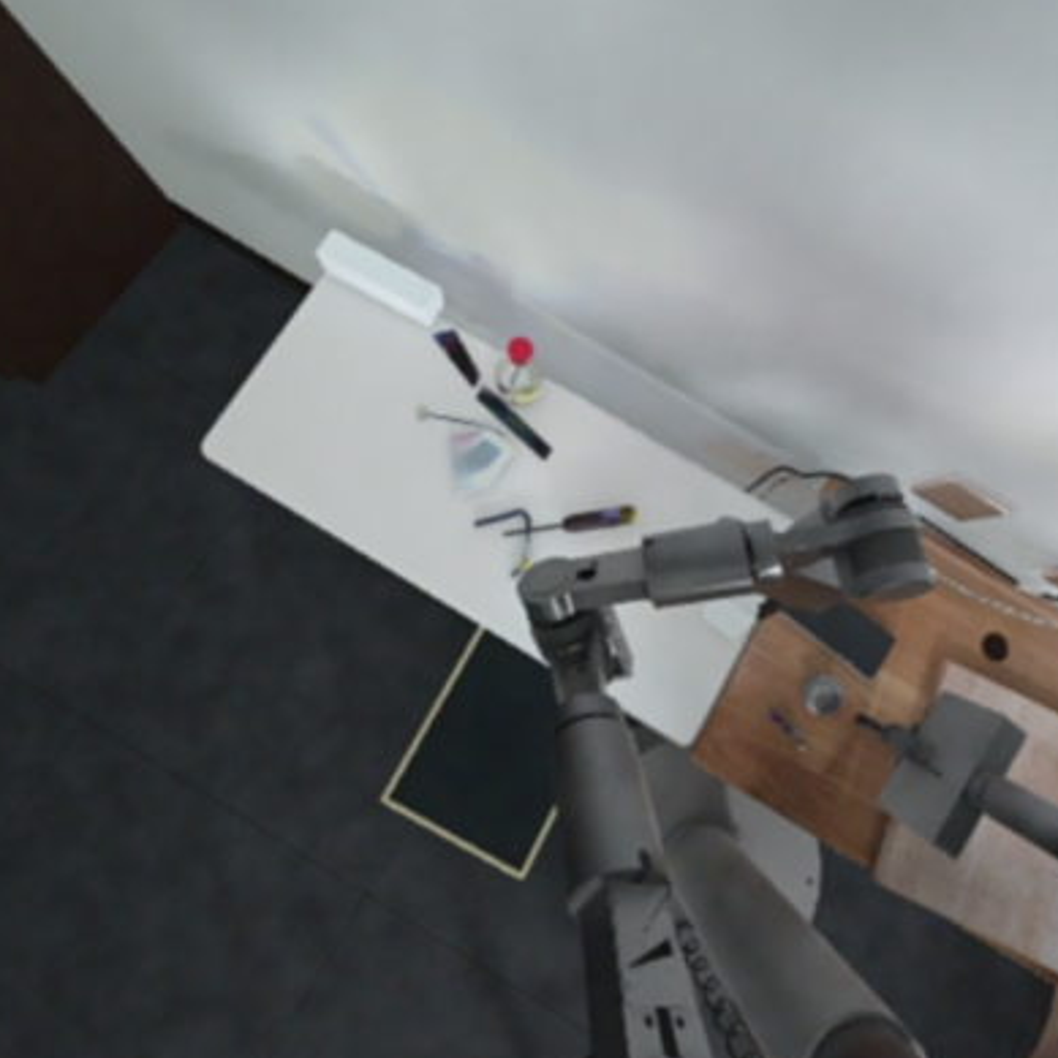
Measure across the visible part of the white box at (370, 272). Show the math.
Physical size ≈ 19.7 cm
Edge pixels: (320, 245), (440, 310)
Size in the image = √((440 − 320)² + (310 − 245)²) = 136 px
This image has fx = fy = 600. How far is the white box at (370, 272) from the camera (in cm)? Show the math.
Distance = focal length × physical size / size in the image = 600 × 19.7 / 136 = 86.9 cm
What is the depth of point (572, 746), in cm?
47.5
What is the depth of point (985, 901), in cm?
83.5
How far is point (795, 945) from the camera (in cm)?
81.7
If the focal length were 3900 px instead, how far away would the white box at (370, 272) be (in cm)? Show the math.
Distance = focal length × physical size / size in the image = 3900 × 19.7 / 136 = 564.9 cm
